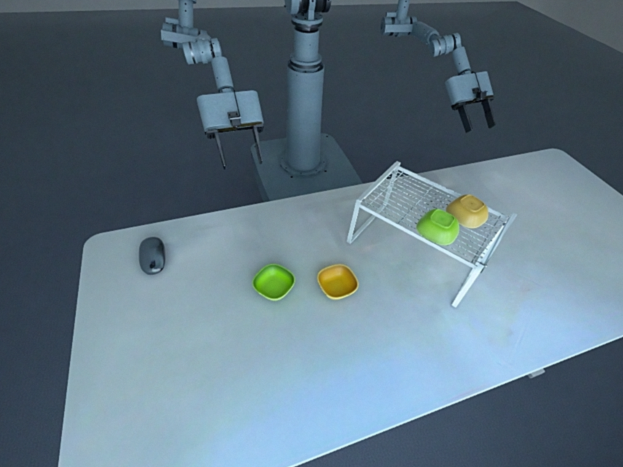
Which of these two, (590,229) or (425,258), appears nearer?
(425,258)

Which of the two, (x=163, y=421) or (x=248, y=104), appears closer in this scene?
(x=163, y=421)

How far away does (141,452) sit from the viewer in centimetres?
60.9

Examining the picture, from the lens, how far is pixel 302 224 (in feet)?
3.320

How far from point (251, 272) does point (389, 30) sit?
3.856 ft

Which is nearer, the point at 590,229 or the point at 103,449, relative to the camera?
the point at 103,449

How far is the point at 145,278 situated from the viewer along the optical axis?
861mm

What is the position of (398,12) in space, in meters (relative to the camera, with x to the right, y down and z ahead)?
(0.355, -0.893, 1.407)

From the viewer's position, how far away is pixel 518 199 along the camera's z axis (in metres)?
1.136

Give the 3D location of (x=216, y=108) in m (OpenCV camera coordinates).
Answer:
(-0.245, -0.321, 0.889)

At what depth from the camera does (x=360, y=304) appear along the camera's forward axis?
837 millimetres

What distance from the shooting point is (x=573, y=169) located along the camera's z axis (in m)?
1.267

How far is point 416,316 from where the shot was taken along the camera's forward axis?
82.2 cm

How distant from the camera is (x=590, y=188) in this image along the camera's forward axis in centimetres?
119.5

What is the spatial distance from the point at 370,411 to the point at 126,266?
0.692 meters

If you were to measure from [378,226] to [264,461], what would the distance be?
669mm

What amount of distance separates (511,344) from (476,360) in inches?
4.13
